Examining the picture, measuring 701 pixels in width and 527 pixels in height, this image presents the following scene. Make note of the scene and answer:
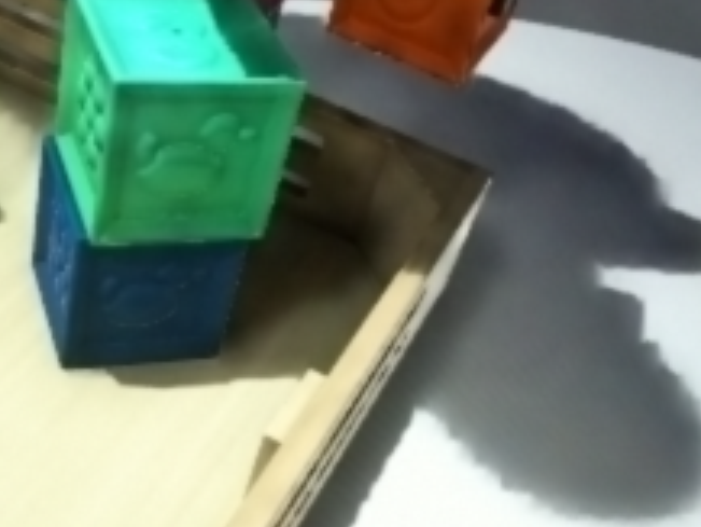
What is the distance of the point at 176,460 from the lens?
12.46 inches

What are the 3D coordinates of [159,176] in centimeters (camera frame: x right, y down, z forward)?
(-5.3, -2.4, 29.6)

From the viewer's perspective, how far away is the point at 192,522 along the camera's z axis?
30.0 centimetres

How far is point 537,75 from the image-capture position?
597mm

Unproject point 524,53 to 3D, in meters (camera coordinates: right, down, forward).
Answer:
(0.091, -0.112, 0.615)

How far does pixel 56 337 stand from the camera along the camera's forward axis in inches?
13.35

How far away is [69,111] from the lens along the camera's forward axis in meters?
0.326

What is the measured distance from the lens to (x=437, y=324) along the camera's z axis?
0.411 metres

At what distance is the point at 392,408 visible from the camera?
36.8cm

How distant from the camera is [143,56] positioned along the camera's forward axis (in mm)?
289
